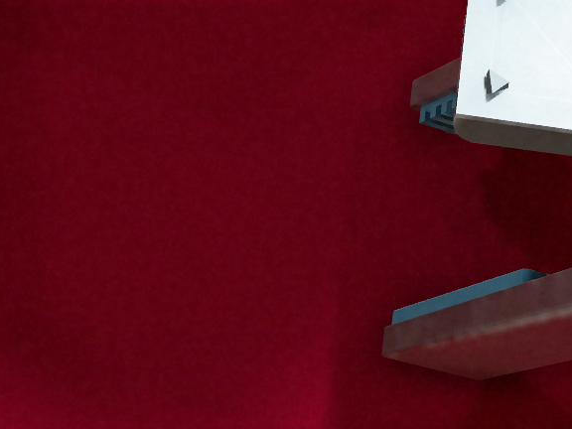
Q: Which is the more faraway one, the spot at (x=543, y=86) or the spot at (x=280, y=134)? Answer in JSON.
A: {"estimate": "spot at (x=280, y=134)"}
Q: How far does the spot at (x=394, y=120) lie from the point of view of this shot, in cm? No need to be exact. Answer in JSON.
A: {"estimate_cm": 54}
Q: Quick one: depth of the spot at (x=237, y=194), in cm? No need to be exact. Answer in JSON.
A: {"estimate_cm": 54}
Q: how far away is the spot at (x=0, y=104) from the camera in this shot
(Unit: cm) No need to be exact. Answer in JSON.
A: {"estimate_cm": 55}
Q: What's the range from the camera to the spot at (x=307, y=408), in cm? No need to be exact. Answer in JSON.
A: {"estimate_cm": 53}
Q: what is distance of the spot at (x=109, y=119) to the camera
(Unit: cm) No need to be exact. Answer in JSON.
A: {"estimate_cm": 55}
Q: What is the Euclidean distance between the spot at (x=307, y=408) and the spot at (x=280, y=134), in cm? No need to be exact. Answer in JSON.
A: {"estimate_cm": 6}
